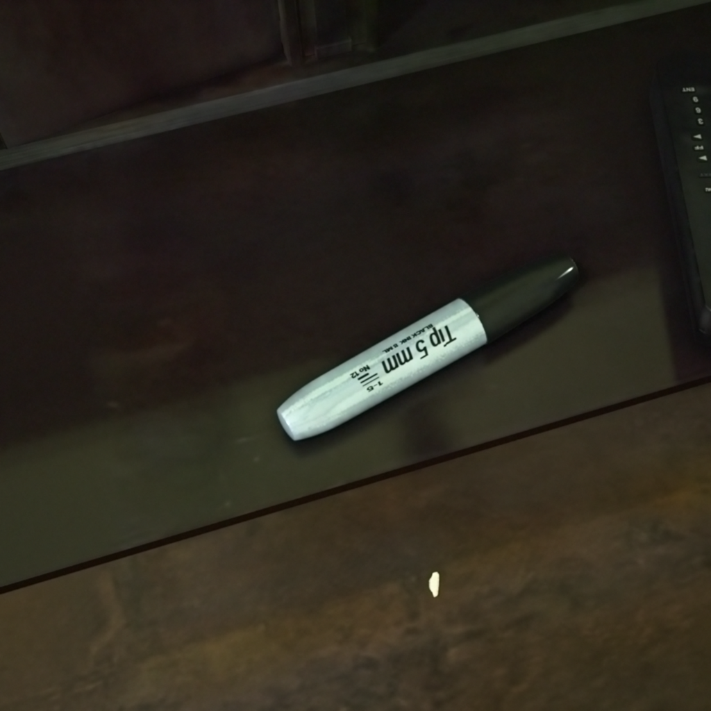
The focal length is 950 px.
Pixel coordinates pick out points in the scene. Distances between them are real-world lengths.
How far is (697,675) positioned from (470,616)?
0.253ft

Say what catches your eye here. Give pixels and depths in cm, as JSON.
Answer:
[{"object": "marker", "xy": [425, 339], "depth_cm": 36.9}]

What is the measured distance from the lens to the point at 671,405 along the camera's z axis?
0.36m

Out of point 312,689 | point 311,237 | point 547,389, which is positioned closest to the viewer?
point 312,689

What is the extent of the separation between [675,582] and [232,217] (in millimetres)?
244

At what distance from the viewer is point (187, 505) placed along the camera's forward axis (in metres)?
0.35

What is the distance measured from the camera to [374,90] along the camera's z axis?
1.589ft

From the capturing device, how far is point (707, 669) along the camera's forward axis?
0.32m

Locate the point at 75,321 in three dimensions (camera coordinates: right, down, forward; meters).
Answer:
(-0.119, -0.015, 0.405)

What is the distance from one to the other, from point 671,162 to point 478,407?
5.70 inches

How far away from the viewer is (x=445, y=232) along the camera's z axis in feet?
1.39

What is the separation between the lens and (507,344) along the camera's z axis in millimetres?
385

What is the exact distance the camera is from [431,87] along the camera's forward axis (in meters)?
0.48

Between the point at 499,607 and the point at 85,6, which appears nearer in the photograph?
the point at 499,607

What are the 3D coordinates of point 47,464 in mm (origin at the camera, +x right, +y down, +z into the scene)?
(-118, 42, 363)

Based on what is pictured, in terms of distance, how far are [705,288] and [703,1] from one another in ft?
0.75

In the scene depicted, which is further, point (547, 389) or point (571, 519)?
point (547, 389)

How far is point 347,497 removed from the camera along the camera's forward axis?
0.35m
